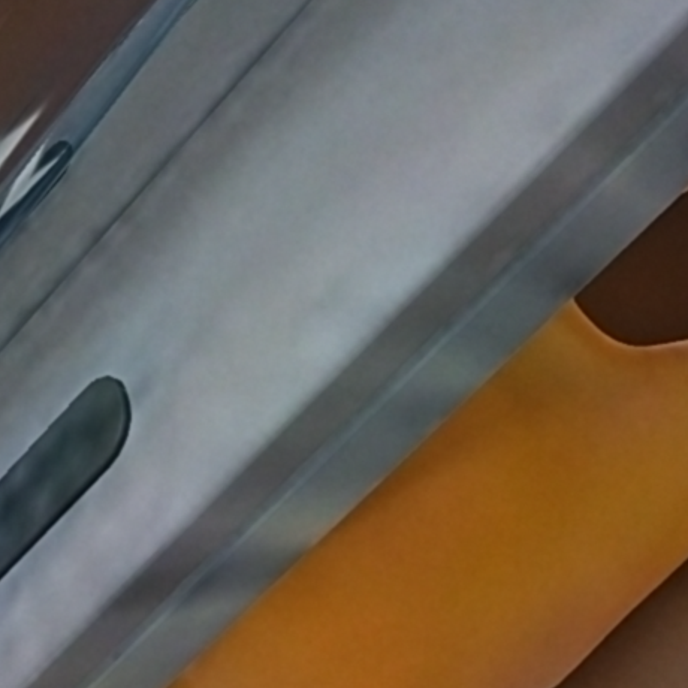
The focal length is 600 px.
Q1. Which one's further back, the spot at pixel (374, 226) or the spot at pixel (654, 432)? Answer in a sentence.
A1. That would be the spot at pixel (654, 432).

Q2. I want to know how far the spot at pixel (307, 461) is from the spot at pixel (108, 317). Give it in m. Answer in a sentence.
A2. It's about 0.021 m.

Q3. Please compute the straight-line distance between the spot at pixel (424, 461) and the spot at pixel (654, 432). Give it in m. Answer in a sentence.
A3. The distance is about 0.023 m.

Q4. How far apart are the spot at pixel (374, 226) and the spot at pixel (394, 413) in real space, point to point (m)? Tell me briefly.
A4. Looks like 0.012 m.

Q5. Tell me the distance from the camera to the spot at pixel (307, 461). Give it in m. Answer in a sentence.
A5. The spot at pixel (307, 461) sits about 0.038 m away.

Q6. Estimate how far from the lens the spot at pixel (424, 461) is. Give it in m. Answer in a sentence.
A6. The depth is 0.048 m.

